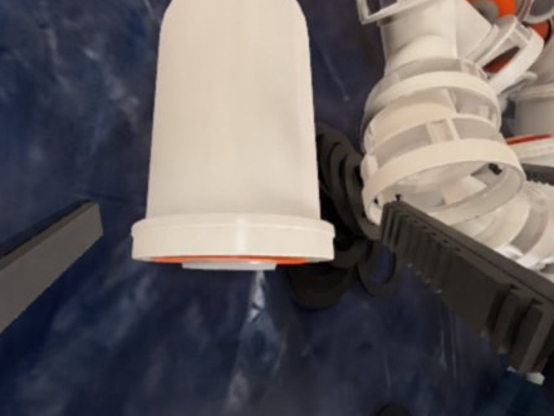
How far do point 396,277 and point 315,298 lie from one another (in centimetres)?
9.6

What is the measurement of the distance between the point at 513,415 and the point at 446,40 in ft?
1.156

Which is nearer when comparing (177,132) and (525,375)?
(177,132)

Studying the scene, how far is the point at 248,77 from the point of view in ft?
0.336

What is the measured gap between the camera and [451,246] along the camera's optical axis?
0.235 feet

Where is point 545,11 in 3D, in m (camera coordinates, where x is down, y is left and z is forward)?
(-0.192, -0.257, 0.336)

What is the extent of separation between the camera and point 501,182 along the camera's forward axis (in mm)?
204

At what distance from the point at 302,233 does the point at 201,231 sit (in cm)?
3.2

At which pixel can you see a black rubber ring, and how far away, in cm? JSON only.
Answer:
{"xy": [354, 158], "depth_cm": 22.3}

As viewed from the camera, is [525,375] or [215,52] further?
[525,375]

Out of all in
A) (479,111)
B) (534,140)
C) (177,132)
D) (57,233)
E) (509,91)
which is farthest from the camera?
(509,91)

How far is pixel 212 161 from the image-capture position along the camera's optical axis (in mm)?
94

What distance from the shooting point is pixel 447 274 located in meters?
0.071

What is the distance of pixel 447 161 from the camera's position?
166 mm

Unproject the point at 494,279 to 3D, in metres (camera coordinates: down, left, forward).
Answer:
(0.013, -0.038, 0.059)

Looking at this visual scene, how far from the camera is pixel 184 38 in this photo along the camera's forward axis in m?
0.108

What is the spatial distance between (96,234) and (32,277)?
3.0 cm

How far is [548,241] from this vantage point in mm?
248
